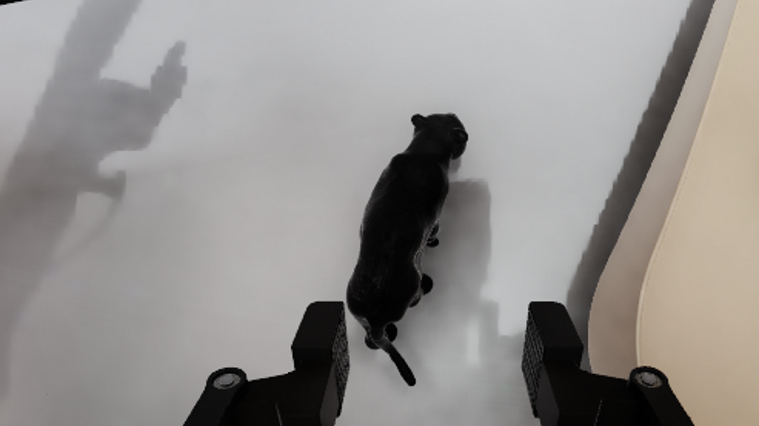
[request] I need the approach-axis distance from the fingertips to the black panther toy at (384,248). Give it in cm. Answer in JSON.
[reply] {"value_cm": 5.8}
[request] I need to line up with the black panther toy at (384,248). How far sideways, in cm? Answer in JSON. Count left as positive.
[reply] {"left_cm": 1.6}
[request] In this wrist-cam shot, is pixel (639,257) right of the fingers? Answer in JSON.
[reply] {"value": true}
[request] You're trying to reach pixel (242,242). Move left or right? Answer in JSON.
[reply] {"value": "left"}
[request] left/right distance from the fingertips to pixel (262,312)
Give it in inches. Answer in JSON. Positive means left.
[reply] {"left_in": 2.9}
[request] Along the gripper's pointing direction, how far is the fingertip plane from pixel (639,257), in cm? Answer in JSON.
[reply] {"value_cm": 4.1}
